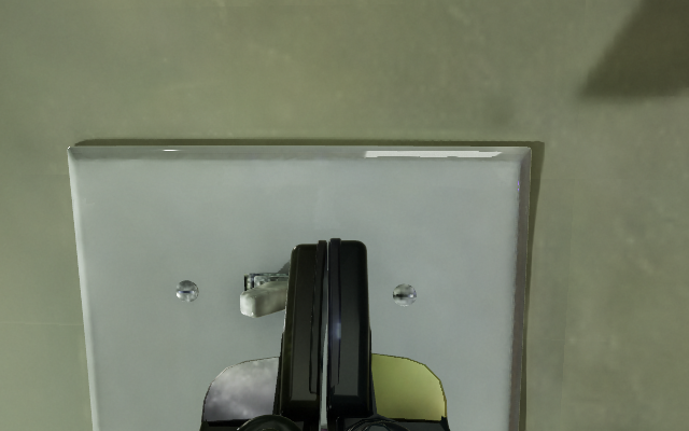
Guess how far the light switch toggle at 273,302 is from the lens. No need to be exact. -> 0.18 m
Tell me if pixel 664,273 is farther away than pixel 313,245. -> Yes
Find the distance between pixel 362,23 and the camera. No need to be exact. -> 0.18 m
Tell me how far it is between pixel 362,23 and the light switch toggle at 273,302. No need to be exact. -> 0.08 m
